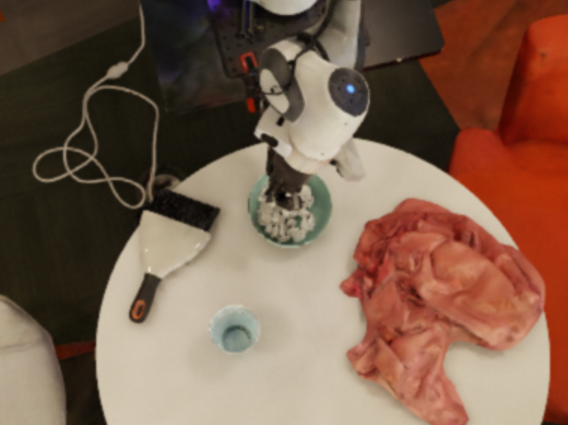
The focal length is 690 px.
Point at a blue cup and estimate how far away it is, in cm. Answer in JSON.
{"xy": [239, 338], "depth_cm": 139.5}
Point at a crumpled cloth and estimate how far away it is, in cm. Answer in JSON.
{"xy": [424, 289], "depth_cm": 134.1}
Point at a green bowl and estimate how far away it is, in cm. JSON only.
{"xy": [319, 191], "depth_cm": 143.3}
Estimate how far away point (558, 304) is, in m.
1.748
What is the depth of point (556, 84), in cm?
165.2
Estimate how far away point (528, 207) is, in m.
1.807
